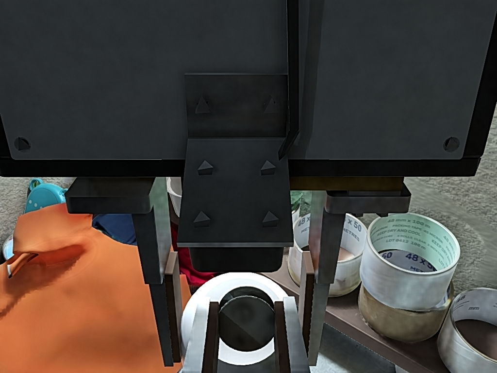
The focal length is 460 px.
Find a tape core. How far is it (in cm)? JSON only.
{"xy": [395, 289], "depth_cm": 40.2}
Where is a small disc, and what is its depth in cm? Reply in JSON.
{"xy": [236, 312], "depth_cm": 15.2}
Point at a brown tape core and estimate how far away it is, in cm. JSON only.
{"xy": [386, 314], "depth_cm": 42.6}
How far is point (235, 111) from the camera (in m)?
0.125
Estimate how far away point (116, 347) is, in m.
0.484
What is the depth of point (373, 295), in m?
0.424
